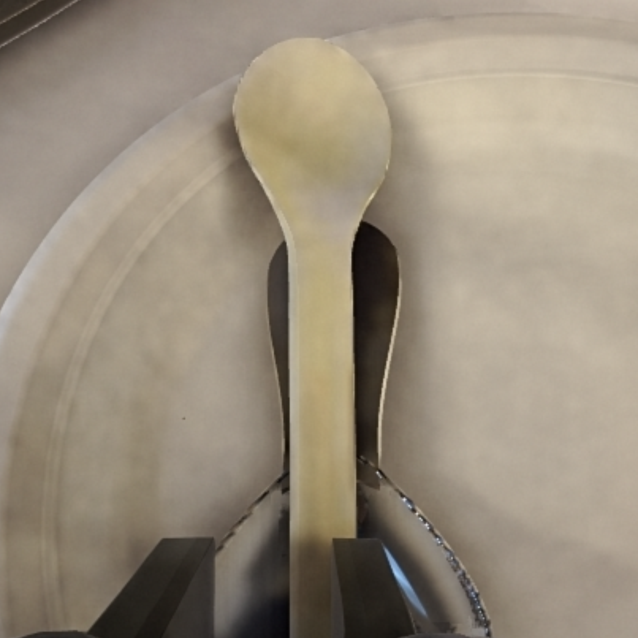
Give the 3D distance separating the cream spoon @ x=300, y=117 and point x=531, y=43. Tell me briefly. 60mm
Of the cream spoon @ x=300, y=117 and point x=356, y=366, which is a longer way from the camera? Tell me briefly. It would be the cream spoon @ x=300, y=117.
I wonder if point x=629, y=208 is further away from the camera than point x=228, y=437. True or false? true
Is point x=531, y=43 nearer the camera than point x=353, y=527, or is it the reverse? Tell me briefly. Point x=353, y=527, I think.
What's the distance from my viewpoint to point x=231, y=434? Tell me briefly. I'd estimate 143mm.
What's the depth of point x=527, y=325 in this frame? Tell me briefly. It's 156mm away.
